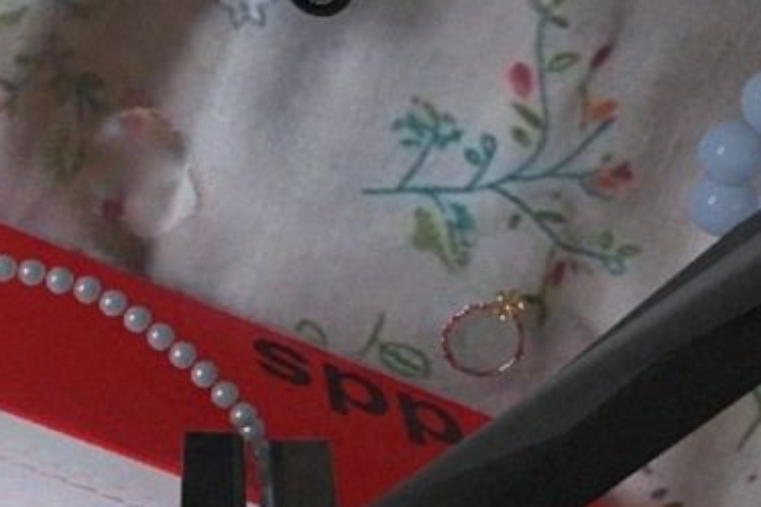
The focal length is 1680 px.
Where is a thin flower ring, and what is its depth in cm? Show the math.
Pixel: (503, 308)
Edges: (447, 358), (520, 321)
Span in the image = √((520 − 447)² + (358 − 321)²) = 82 px
Physical span ≈ 1.4 cm
Depth = focal length × physical span ÷ span in the image = 1680 × 1.4 ÷ 82 = 28.7 cm
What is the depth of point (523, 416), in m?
0.068
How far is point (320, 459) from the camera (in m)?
0.178
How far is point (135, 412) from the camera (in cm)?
24.8
